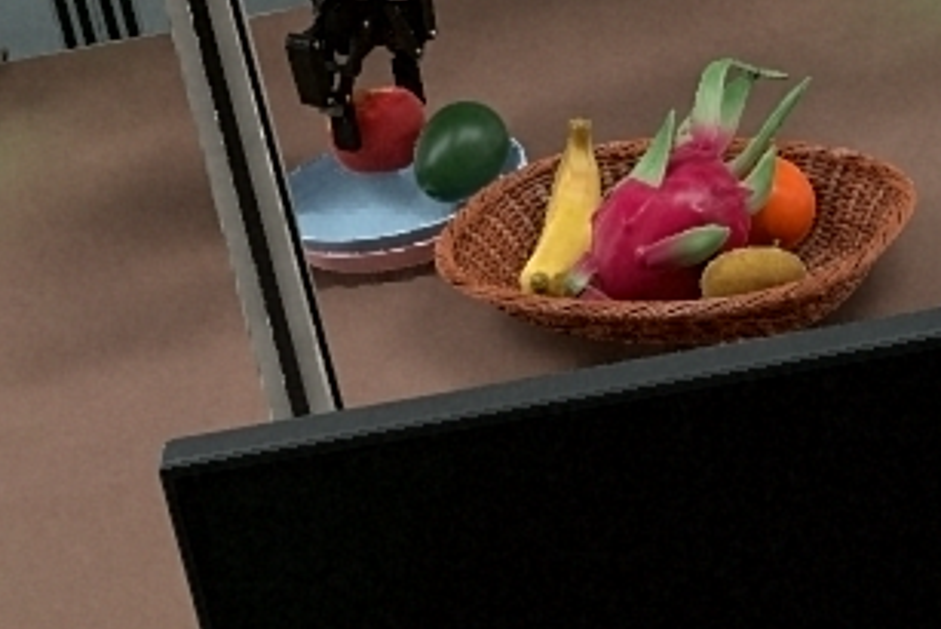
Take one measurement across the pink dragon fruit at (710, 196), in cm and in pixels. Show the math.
Actual span ≈ 8.5 cm
Endpoints: (641, 161), (750, 216)
Span in the image = √((750 − 641)² + (216 − 161)²) = 122 px
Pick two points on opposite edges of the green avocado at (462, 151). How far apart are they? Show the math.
Actual span ≈ 6.9 cm
Endpoints: (414, 151), (508, 151)
Span in the image = 508 − 414 = 94 px
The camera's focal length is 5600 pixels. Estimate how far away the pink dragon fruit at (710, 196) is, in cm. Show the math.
Depth = focal length × actual span ÷ span in the image = 5600 × 8.5 ÷ 122 = 390.2 cm
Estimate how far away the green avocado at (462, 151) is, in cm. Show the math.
Depth = focal length × actual span ÷ span in the image = 5600 × 6.9 ÷ 94 = 411.1 cm
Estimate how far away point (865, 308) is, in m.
3.88
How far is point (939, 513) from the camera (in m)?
2.83
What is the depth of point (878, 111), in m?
4.17
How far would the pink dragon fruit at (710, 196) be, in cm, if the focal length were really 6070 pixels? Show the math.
Depth = focal length × actual span ÷ span in the image = 6070 × 8.5 ÷ 122 = 422.9 cm
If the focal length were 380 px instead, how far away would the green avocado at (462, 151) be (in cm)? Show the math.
Depth = focal length × actual span ÷ span in the image = 380 × 6.9 ÷ 94 = 27.9 cm
